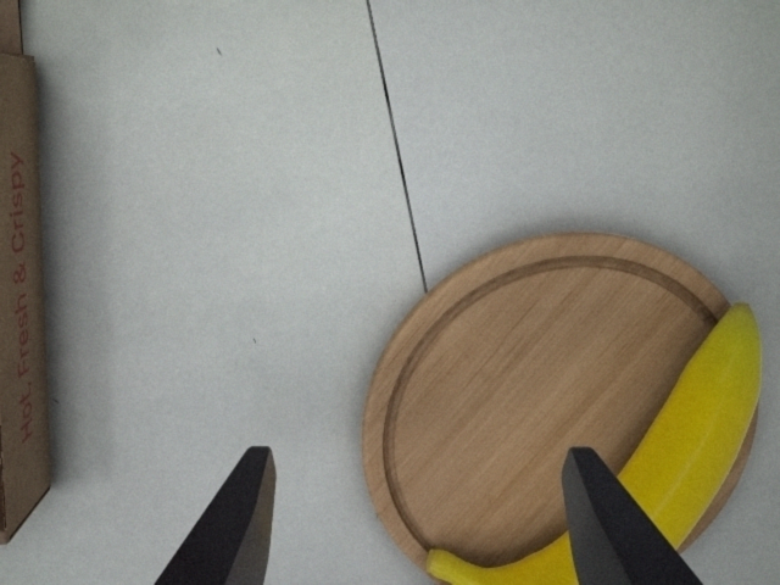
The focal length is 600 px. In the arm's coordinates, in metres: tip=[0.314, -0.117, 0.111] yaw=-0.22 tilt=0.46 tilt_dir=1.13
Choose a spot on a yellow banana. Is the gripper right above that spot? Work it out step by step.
Yellow banana: pixel (690, 479)
Going straight down, the gripper lands at: (366, 282)
Error right in the picture ≈ 0.131 m
Error up in the picture ≈ -0.075 m
Picture right, in the arm's axes = (cos(yaw), sin(yaw)) = (cos(-0.22), sin(-0.22)) = (0.976, -0.218)
Picture up, in the arm's axes = (-sin(yaw), cos(yaw)) = (0.218, 0.976)
Move = error right · picture right + error up · picture up = 0.131 · (0.976, -0.218) + (-0.075) · (0.218, 0.976) = (0.112, -0.102) m
Goal = tip + move = (0.314, -0.117) + (0.112, -0.102) = (0.426, -0.219) m
Distance to move = √(0.112² + (-0.102)²) = 0.151 m
Lined up (within 0.02 m)? 0.151 ≥ 0.02, so no
